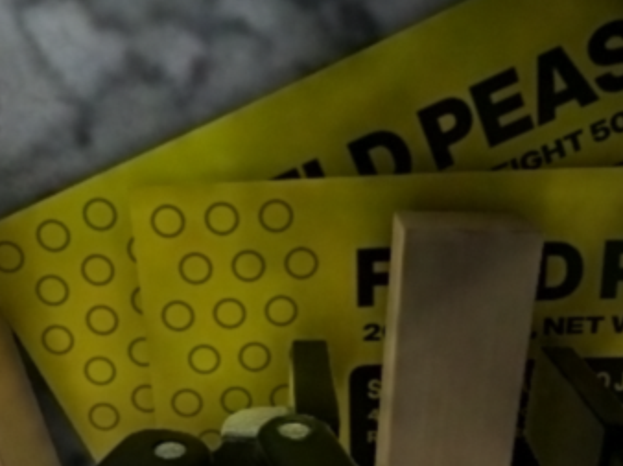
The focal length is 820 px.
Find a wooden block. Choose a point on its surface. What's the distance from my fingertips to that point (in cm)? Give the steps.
Where the fingertips would meet: pixel (423, 382), depth ≈ 17.1 cm
Wooden block: pixel (445, 426), depth ≈ 15.9 cm
Forward = object depth − fingertip depth = 15.9 − 17.1 = -1.2 cm
Right of the fingertips ≈ 0.2 cm
Down from the fingertips ≈ 0.8 cm
Total distance = √(forward² + right² + down²) = √((-1.2)² + 0.2² + 0.8²) = 1.5 cm
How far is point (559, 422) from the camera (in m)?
0.152
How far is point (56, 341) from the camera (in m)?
0.170
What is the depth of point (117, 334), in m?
0.170
